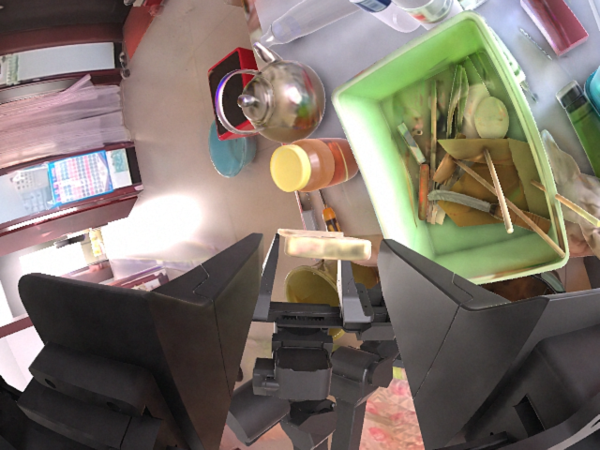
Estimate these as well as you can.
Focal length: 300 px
What depth does the camera see the light wooden spatula @ (311, 249) at? about 81 mm
How far from point (234, 232) is the steel kettle @ (289, 123)? about 1299 mm
Work out whether the kettle lid @ (255, 94) or point (234, 232) is the more distant one. point (234, 232)
Which of the steel kettle @ (289, 123) or point (478, 201) is the shorter distance from the camera? point (478, 201)
